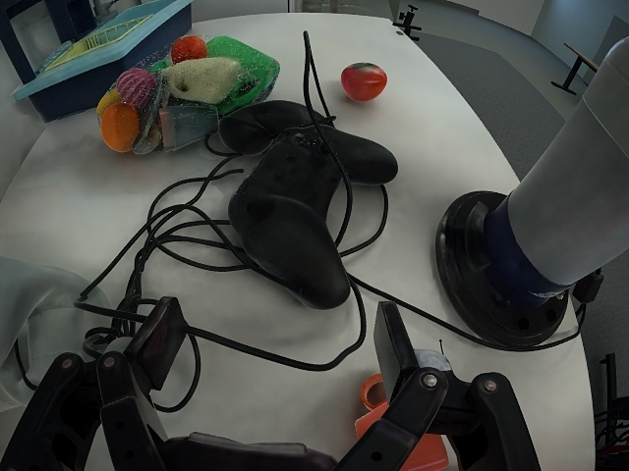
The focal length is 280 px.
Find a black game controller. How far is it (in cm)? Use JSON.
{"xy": [303, 187], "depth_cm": 19.8}
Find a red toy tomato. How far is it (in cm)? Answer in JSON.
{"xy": [363, 79], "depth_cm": 29.7}
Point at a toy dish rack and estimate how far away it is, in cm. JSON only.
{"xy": [73, 54], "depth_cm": 30.0}
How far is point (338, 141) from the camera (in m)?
0.222
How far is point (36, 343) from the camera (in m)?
0.103
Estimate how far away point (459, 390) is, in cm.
6.8
